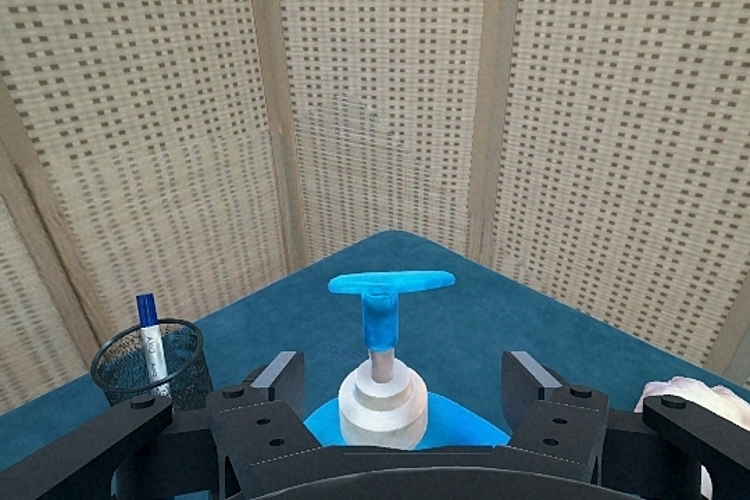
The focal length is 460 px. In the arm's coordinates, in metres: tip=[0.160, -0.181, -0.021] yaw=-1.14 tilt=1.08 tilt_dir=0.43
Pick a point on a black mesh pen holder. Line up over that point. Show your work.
Black mesh pen holder: at (111, 389)
Where the gripper would land: (402, 425)
Error right in the picture ≈ -0.229 m
Error up in the picture ≈ 0.146 m
Picture right, in the arm's axes = (cos(yaw), sin(yaw)) = (cos(-1.14), sin(-1.14)) = (0.418, -0.909)
Picture up, in the arm's axes = (-sin(yaw), cos(yaw)) = (0.909, 0.418)
Move = error right × picture right + error up × picture up = -0.229 × (0.418, -0.909) + 0.146 × (0.909, 0.418) = (0.037, 0.269) m
New position = tip + move = (0.160, -0.181) + (0.037, 0.269) = (0.197, 0.088) m
Length of the move = √(0.037² + 0.269²) = 0.272 m
Lined up to begin with (within 0.02 m)? 0.272 ≥ 0.02, so no
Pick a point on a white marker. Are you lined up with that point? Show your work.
White marker: at (159, 364)
Where the gripper would land: (402, 425)
Error right in the picture ≈ -0.220 m
Error up in the picture ≈ 0.198 m
Picture right, in the arm's axes = (cos(yaw), sin(yaw)) = (cos(-1.14), sin(-1.14)) = (0.418, -0.909)
Picture up, in the arm's axes = (-sin(yaw), cos(yaw)) = (0.909, 0.418)
Move = error right × picture right + error up × picture up = -0.220 × (0.418, -0.909) + 0.198 × (0.909, 0.418) = (0.088, 0.283) m
New position = tip + move = (0.160, -0.181) + (0.088, 0.283) = (0.248, 0.102) m
Length of the move = √(0.088² + 0.283²) = 0.296 m
Lined up (within 0.02 m)? 0.296 ≥ 0.02, so no
